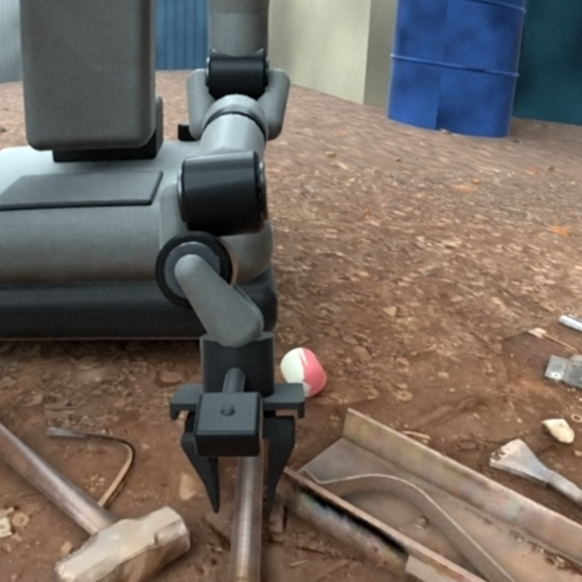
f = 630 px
Question: pixel (362, 373) further than 20 inches from cam
(yes/no)
Answer: Yes.

Question: camera to pixel (67, 439) distance pls
Report lengths in inches. Answer in a sentence.
Answer: Along the camera's viewing axis, pixel (67, 439) is 23.6 inches out.

Question: Find the depth of pixel (412, 350). Report lengths in inches. Answer in a sentence.
Answer: The range from the camera to pixel (412, 350) is 32.1 inches.

Question: Depth check: which is nearer the camera, pixel (381, 200) or pixel (332, 274)? Answer in a sentence.
Answer: The nearer to the camera, of pixel (381, 200) and pixel (332, 274), is pixel (332, 274).

